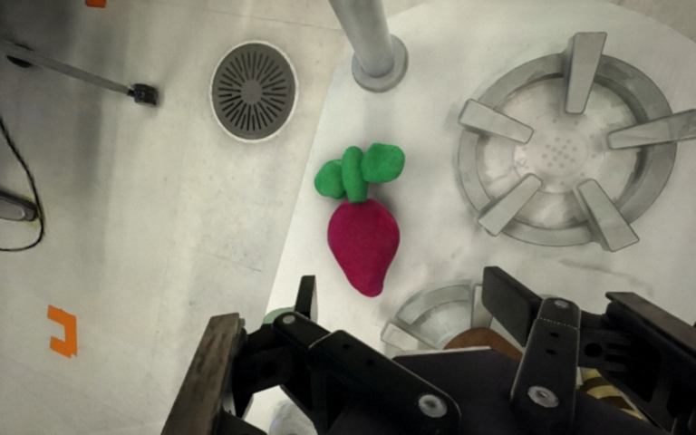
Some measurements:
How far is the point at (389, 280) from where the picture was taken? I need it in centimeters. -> Around 25.6 centimeters.
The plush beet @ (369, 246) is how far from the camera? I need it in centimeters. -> Around 20.8 centimeters.
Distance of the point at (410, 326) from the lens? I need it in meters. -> Around 0.239 meters.
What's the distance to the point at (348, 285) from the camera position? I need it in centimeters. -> Around 26.5 centimeters.
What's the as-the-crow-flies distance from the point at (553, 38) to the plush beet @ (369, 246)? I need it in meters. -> Around 0.193 meters.
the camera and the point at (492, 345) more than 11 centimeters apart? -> Yes.
